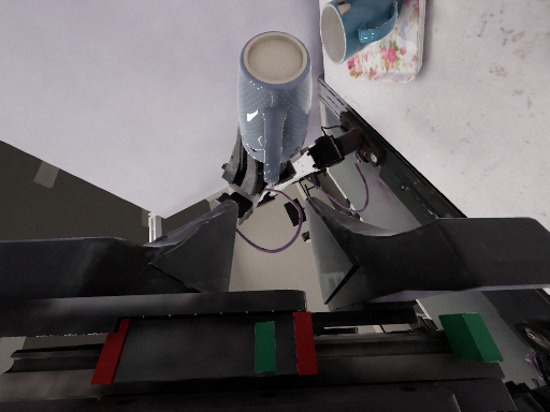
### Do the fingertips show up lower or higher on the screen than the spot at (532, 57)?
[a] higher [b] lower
b

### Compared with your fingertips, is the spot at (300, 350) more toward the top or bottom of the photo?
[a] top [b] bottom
b

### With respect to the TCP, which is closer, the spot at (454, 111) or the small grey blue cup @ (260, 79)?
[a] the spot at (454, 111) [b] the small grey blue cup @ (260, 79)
b

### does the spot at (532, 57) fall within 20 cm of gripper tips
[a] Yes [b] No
b

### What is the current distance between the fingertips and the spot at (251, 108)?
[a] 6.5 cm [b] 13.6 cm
a

